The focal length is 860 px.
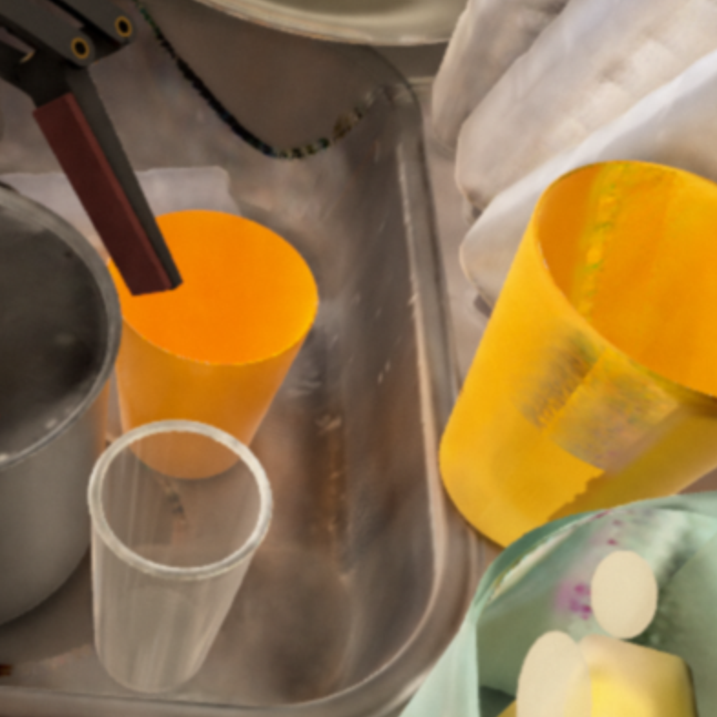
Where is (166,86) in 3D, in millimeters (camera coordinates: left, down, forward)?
(112, -156, 505)

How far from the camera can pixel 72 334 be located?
30.6 cm

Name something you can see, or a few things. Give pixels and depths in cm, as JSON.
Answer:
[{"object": "yellow cup", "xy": [604, 367], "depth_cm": 22.5}, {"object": "clear glass", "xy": [155, 542], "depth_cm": 35.3}]

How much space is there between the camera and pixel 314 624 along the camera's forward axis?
0.390 meters

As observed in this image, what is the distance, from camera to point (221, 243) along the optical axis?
411 mm

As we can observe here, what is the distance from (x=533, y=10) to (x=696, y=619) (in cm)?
29.5

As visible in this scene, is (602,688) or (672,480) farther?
(672,480)

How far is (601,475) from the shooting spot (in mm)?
253

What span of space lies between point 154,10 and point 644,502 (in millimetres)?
409

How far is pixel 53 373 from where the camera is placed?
0.962ft

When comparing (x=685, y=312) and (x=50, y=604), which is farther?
(x=50, y=604)

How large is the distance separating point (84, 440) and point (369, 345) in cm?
17.1

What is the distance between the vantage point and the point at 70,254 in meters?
0.331

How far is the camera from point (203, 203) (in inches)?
18.53

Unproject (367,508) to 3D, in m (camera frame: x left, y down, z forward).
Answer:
(-0.004, 0.069, 0.390)

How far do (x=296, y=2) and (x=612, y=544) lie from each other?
0.400m

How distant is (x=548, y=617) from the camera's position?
0.193 m

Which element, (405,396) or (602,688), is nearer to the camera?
(602,688)
